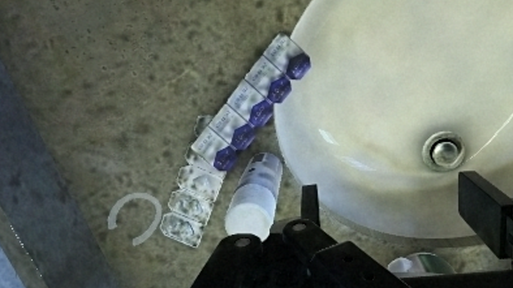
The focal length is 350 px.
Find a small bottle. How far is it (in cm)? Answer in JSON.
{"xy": [259, 168], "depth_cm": 31.5}
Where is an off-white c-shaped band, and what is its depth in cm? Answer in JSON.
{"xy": [159, 211], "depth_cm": 37.2}
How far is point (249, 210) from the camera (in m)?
0.248
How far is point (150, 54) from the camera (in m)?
0.342
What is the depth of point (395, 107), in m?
0.507
